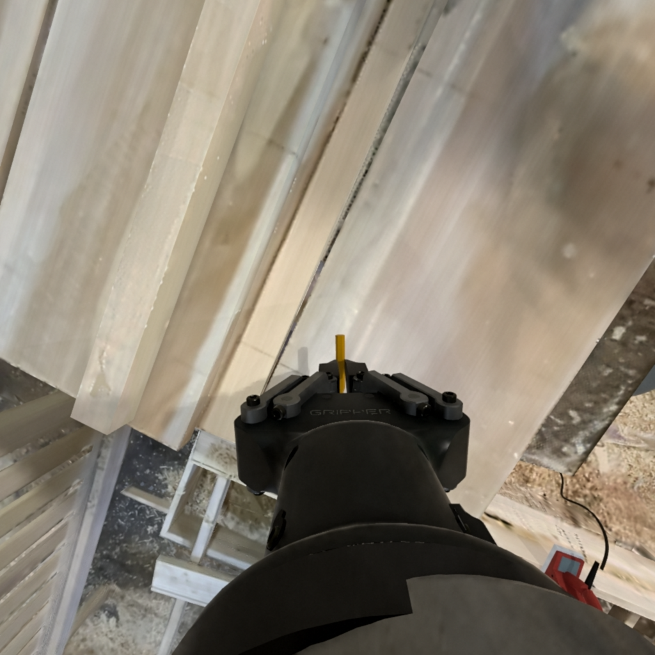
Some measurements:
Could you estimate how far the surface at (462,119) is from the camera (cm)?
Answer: 23.7 cm.
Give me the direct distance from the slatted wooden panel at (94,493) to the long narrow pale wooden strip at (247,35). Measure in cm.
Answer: 125.5 cm.
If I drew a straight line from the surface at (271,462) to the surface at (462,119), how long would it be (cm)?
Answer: 28.3 cm.
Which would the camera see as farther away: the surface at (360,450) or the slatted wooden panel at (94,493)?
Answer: The slatted wooden panel at (94,493).
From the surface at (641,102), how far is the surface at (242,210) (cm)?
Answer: 31.9 cm.
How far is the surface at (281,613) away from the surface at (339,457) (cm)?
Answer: 4.2 cm.
